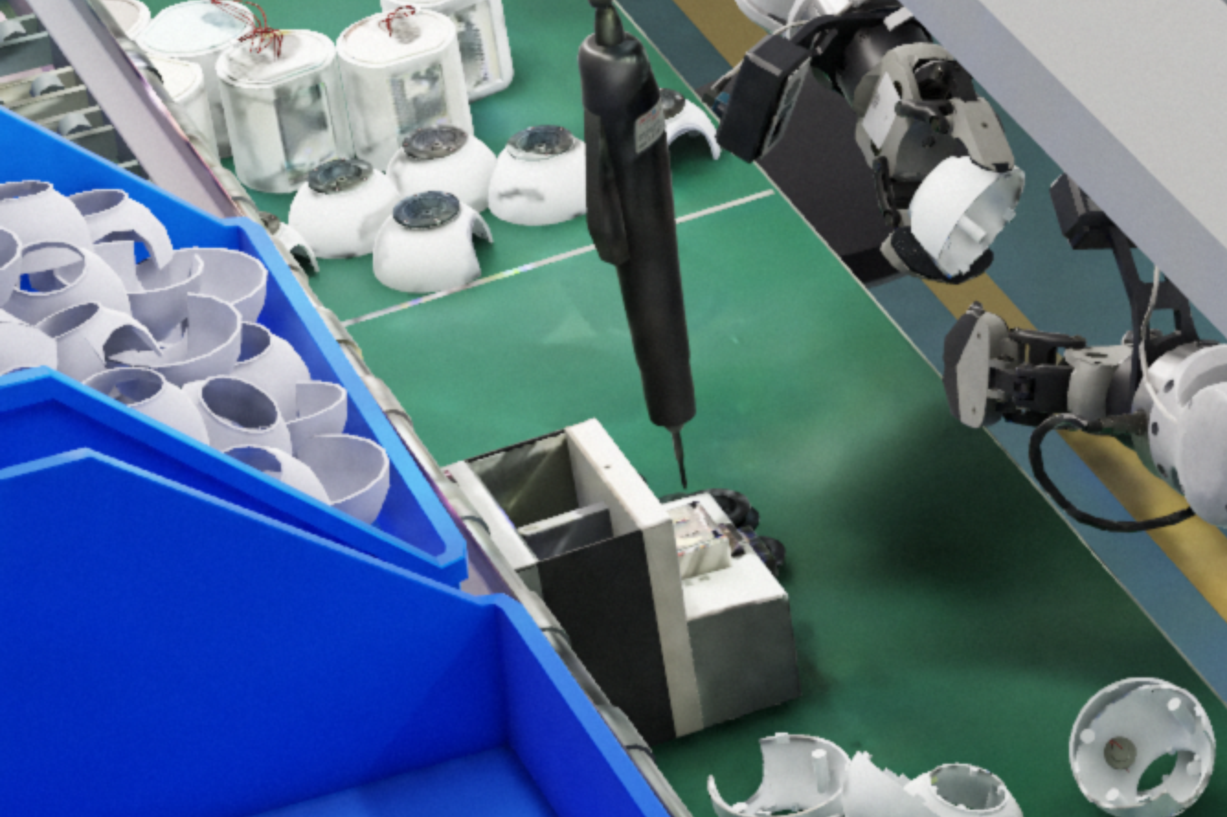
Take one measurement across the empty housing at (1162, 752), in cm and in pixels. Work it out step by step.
Physical size ≈ 7.3 cm
Endpoints: (1076, 752), (1214, 752)
Apparent size = 1214 - 1076 = 138 px
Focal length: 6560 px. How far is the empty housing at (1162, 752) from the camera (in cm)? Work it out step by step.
Depth = focal length · physical size / apparent size = 6560 · 7.3 / 138 = 347.0 cm
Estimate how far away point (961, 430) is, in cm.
378.1
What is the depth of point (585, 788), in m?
3.003
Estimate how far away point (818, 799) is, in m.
3.470
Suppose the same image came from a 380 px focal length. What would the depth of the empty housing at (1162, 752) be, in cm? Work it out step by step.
Depth = focal length · physical size / apparent size = 380 · 7.3 / 138 = 20.1 cm
